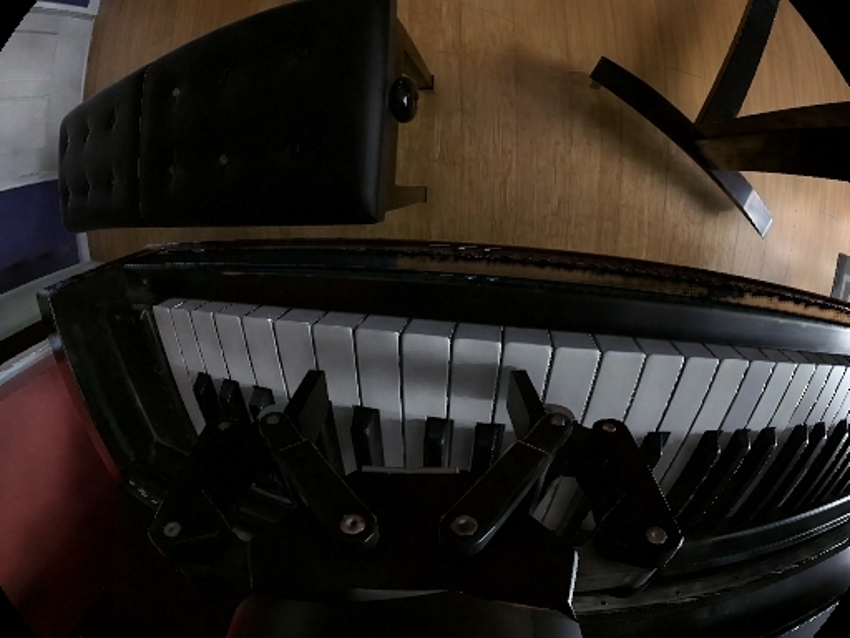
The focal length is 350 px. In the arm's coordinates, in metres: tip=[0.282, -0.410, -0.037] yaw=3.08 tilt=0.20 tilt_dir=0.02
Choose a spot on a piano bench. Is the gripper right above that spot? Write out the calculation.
Piano bench: at (327, 142)
Going straight down, the gripper lands at: (425, 356)
Offset right in the picture ≈ -0.171 m
Offset up in the picture ≈ 0.154 m
Picture right, in the arm's axes = (cos(yaw), sin(yaw)) = (cos(3.08), sin(3.08)) = (-0.998, 0.062)
Picture up, in the arm's axes = (-sin(yaw), cos(yaw)) = (-0.062, -0.998)
Move = offset right × picture right + offset up × picture up = -0.171 × (-0.998, 0.062) + 0.154 × (-0.062, -0.998) = (0.161, -0.164) m
Target = tip + move = (0.282, -0.410) + (0.161, -0.164) = (0.443, -0.574) m
Distance to move = √(0.161² + (-0.164)²) = 0.230 m
Lined up (within 0.02 m)? 0.230 ≥ 0.02, so no
